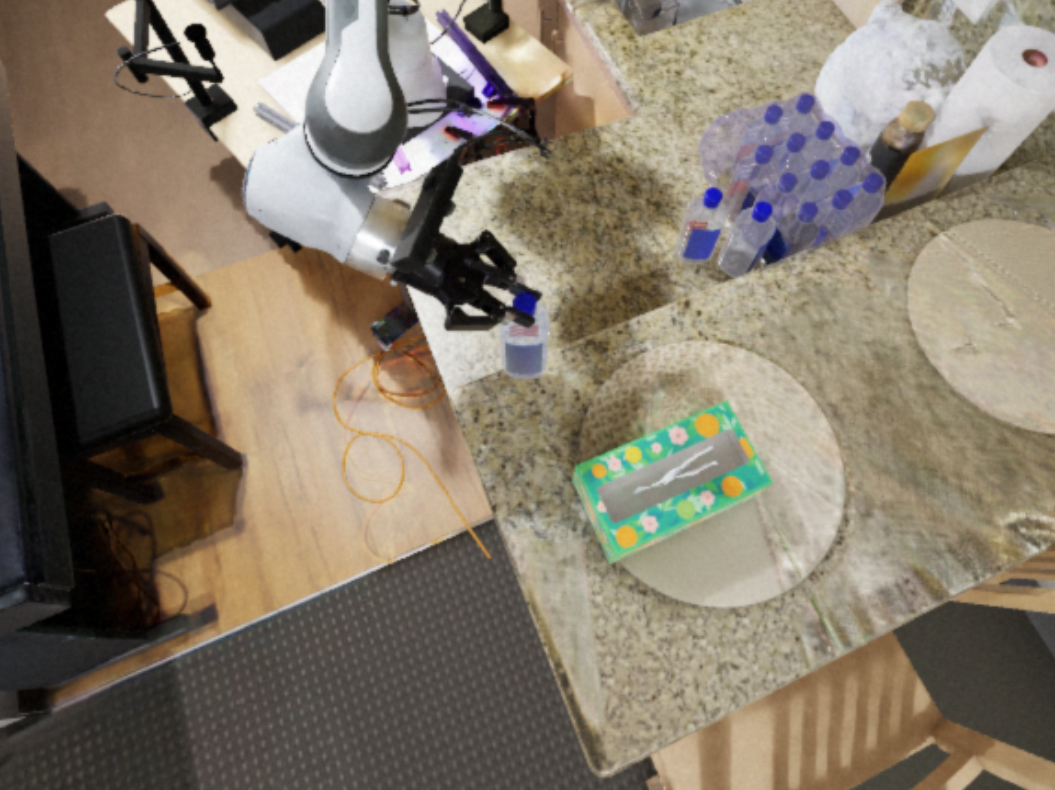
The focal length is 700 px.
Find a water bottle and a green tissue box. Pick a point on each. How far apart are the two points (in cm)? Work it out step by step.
Water bottle: at (526, 357), depth: about 91.9 cm
Green tissue box: at (664, 451), depth: about 91.2 cm
Gap across the image: about 21.8 cm
Depth gap = 91.9 - 91.2 = 0.7 cm
Distance = sqrt(gap across the image^2 + depth gap^2) = sqrt(21.8^2 + 0.7^2) = 21.8 cm
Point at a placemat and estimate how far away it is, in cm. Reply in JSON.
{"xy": [993, 340], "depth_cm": 108.3}
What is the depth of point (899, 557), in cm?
95.1
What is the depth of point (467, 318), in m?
0.807
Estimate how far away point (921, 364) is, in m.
1.072
